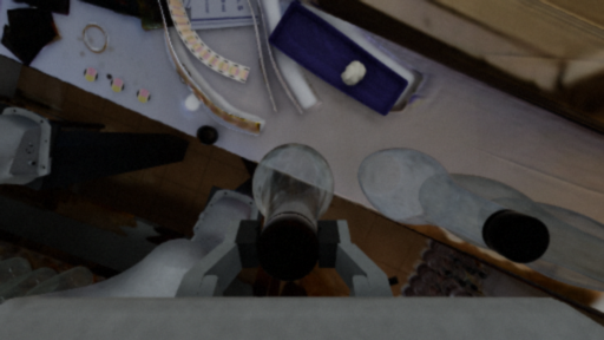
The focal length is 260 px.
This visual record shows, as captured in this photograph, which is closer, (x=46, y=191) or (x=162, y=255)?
(x=162, y=255)

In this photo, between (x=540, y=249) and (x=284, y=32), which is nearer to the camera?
(x=540, y=249)

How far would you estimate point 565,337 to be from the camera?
0.250 ft

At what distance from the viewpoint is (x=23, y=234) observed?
120.2 centimetres

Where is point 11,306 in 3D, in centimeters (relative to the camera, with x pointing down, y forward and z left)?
(4.4, 8.5, 9.4)

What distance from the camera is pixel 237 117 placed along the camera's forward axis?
42.4 cm

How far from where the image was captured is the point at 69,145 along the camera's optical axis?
841 millimetres

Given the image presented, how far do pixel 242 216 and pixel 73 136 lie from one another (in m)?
0.737

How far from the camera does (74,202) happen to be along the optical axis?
1.184 meters

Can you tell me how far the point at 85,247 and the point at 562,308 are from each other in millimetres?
1593

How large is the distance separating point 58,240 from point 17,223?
19.6 cm

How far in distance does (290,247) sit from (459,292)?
64.76 inches

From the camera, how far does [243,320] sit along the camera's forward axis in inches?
3.16

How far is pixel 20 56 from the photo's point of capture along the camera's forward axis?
0.420 metres

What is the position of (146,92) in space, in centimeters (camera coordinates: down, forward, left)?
(-12.7, 43.1, 25.5)

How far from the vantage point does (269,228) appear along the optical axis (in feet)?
0.392

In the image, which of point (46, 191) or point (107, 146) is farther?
point (46, 191)

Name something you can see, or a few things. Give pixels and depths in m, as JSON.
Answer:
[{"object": "bottle", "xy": [278, 191], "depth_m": 0.180}, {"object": "purple tray", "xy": [326, 47], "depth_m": 0.422}]
